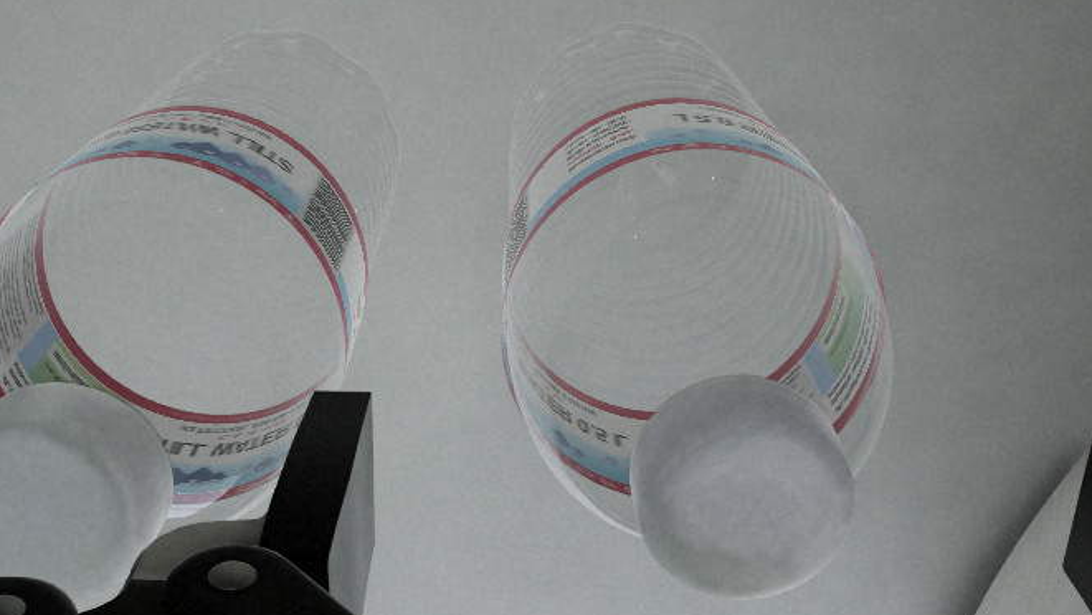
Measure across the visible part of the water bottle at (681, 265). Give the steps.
True size ~ 5.8 cm
Edges: (500, 317), (852, 218)
Apparent size = sqrt((852 - 500)**2 + (317 - 218)**2) = 366 px
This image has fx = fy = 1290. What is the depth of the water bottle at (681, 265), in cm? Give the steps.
Distance from the camera = focal length * true size / apparent size = 1290 * 5.8 / 366 = 20.4 cm
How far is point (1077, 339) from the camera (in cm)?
36.2
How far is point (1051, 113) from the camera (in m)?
0.336
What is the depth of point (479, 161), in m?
0.346
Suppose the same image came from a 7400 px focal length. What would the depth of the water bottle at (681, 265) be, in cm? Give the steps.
Distance from the camera = focal length * true size / apparent size = 7400 * 5.8 / 366 = 117.3 cm
